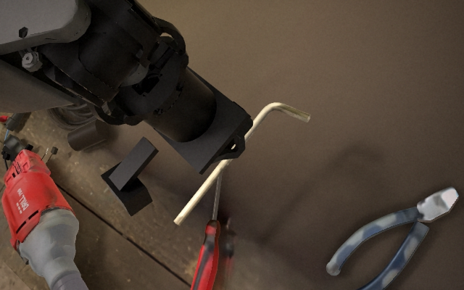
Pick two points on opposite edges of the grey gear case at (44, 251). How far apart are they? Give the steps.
Physical span ≈ 7.4 cm
Edges: (20, 255), (75, 248)
Span in pixels = sqrt((75 - 20)^2 + (255 - 248)^2) = 55 px
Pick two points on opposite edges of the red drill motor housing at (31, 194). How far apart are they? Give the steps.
Physical span ≈ 8.0 cm
Edges: (3, 206), (56, 185)
Span in pixels = sqrt((56 - 3)^2 + (206 - 185)^2) = 57 px
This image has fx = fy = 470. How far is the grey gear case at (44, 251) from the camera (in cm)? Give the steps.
Distance from the camera = focal length * physical span / span in pixels = 470 * 7.4 / 55 = 63.2 cm
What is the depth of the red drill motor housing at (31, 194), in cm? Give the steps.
Distance from the camera = focal length * physical span / span in pixels = 470 * 8.0 / 57 = 66.0 cm
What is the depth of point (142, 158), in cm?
40.7
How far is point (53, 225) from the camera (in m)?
0.627
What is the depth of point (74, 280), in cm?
59.5
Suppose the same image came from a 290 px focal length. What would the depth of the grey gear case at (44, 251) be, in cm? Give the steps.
Distance from the camera = focal length * physical span / span in pixels = 290 * 7.4 / 55 = 39.0 cm
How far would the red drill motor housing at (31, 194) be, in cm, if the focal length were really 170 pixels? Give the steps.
Distance from the camera = focal length * physical span / span in pixels = 170 * 8.0 / 57 = 23.9 cm
